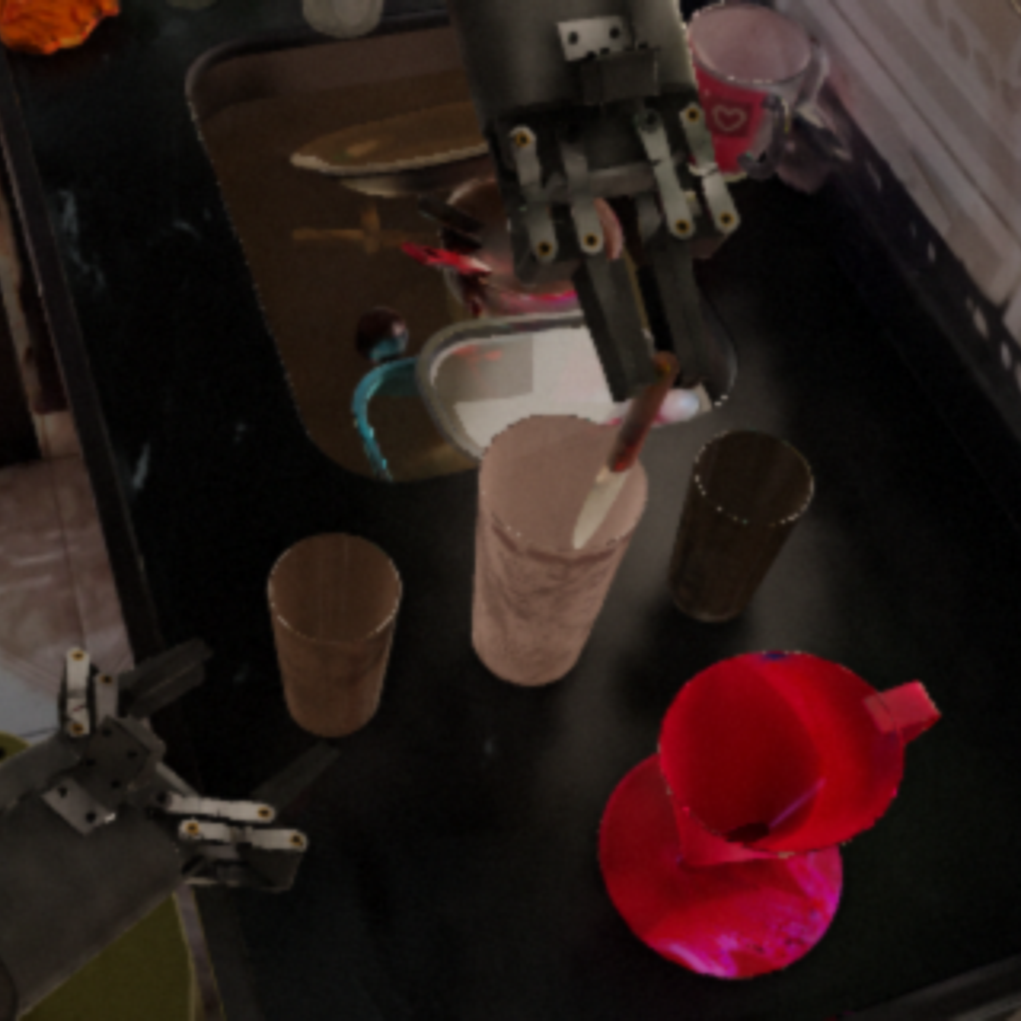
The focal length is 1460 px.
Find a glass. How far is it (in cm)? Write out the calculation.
Position in the image: (770, 496)
Endpoints: (682, 510), (784, 543)
Span in the image = √((784 − 682)² + (543 − 510)²) = 107 px
Actual span ≈ 5.8 cm
Depth = focal length × actual span / span in the image = 1460 × 5.8 / 107 = 79.1 cm
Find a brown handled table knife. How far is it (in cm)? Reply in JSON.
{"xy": [617, 451], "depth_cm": 64.9}
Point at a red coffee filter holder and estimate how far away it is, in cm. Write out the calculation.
Position in the image: (745, 812)
Endpoints: (667, 957), (826, 660)
Span in the image = √((826 − 667)² + (957 − 660)²) = 337 px
Actual span ≈ 17.4 cm
Depth = focal length × actual span / span in the image = 1460 × 17.4 / 337 = 75.4 cm
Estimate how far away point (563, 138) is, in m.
0.59
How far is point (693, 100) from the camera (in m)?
0.61
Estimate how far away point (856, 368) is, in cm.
98.6
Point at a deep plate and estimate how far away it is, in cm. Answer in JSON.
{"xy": [419, 183], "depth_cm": 108.2}
